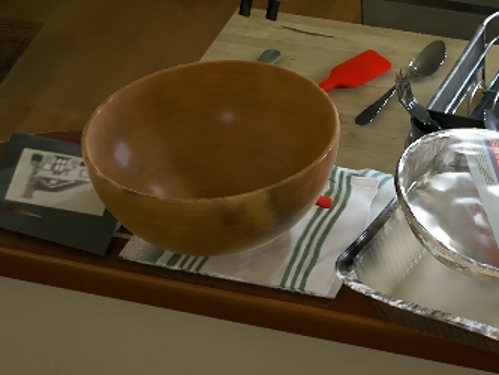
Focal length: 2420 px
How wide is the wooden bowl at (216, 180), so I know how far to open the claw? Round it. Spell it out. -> twenty-eight centimetres
